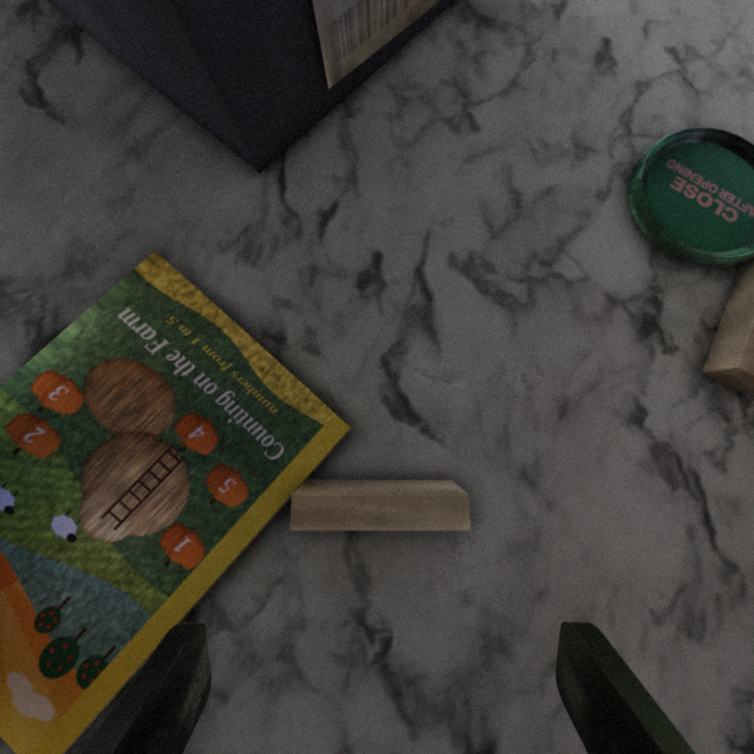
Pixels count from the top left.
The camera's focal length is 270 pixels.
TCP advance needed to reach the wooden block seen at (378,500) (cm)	3.5
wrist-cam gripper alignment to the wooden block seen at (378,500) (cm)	0.1 left / 0.9 up
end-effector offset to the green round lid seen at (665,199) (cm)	16.8 right / 15.7 up / 10.3 forward
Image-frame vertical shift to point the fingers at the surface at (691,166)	up
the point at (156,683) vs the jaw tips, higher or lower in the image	lower
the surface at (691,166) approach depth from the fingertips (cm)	11.0
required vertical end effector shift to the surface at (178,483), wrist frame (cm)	0.8 up
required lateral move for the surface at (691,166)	right
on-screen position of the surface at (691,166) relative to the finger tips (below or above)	above
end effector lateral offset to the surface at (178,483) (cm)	9.6 left
